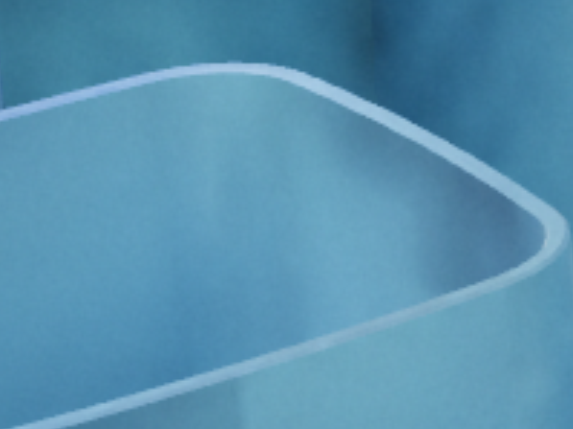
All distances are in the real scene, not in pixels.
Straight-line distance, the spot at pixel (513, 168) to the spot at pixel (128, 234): 109 mm.
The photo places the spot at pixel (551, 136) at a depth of 570 mm.
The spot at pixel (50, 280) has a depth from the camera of 480 mm.
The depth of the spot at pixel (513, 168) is 582 mm.
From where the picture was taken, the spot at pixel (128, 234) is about 482 mm away.
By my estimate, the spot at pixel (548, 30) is 564 mm from the camera.
